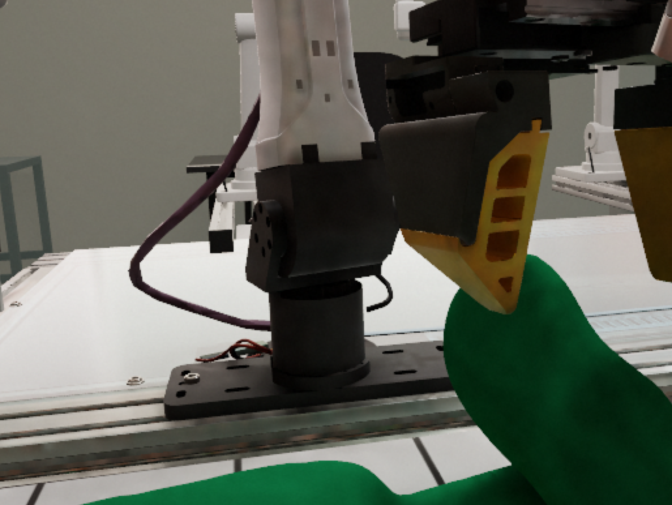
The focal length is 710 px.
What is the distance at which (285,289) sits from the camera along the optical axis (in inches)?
17.59

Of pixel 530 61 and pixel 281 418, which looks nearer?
pixel 530 61

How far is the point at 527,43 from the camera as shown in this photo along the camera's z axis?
0.702ft

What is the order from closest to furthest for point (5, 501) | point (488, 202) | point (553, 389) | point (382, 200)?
point (488, 202)
point (553, 389)
point (5, 501)
point (382, 200)

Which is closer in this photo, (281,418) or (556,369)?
(556,369)

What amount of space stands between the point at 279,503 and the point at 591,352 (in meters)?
0.129

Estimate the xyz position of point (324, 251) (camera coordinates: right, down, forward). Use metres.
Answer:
(-0.007, -0.001, 0.421)

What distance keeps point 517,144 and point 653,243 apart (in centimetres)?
10.2

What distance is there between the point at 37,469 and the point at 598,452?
0.359 m

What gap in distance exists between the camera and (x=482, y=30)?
0.207 metres

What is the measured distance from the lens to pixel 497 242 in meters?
0.218

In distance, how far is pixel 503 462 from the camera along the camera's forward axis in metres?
0.372

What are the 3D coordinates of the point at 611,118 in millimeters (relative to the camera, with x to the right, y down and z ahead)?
(509, -249, 1285)

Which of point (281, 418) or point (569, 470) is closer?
point (569, 470)

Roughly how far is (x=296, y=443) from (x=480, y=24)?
31.5 centimetres

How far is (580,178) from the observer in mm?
1286

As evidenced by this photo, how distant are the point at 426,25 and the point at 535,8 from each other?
0.149 ft

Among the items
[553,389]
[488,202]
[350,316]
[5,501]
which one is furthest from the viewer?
[350,316]

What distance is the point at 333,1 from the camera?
1.374ft

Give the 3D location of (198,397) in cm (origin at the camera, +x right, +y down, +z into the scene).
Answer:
(-8.5, 9.1, 45.5)

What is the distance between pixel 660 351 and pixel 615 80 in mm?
886

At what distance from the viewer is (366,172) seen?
42.6cm

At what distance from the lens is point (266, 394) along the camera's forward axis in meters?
0.453
